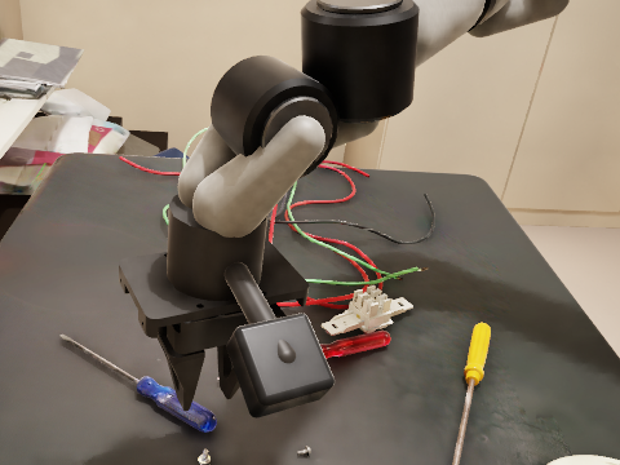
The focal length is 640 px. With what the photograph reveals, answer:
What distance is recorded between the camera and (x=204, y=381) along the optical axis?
0.531m

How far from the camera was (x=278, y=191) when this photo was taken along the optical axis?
331mm

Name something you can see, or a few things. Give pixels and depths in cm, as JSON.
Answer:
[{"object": "yellow handled screwdriver", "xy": [475, 351], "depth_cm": 58.8}, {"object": "white switch module", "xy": [372, 314], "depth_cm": 60.8}, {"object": "grey folder", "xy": [34, 69], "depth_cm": 152.4}, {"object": "blue handled screwdriver", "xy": [194, 419], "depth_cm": 47.7}]

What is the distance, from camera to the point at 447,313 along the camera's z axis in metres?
0.665

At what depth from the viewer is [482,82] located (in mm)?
2185

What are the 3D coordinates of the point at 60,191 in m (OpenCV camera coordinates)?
(-0.316, -0.051, 0.790)

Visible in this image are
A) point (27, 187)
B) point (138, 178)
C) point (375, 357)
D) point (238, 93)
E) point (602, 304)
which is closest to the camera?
point (238, 93)

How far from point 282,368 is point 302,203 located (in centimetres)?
53.7

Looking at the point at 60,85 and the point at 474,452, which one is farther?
the point at 60,85

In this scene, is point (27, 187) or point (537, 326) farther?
point (27, 187)

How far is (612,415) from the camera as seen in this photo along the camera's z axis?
0.562 metres

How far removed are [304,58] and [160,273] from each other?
0.492 feet

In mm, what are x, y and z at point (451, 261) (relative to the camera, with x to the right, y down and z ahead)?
(166, 34, 759)

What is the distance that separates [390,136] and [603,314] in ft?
2.922

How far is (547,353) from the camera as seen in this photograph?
0.627 metres

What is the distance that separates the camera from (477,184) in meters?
0.973

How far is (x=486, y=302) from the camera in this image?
0.691 m
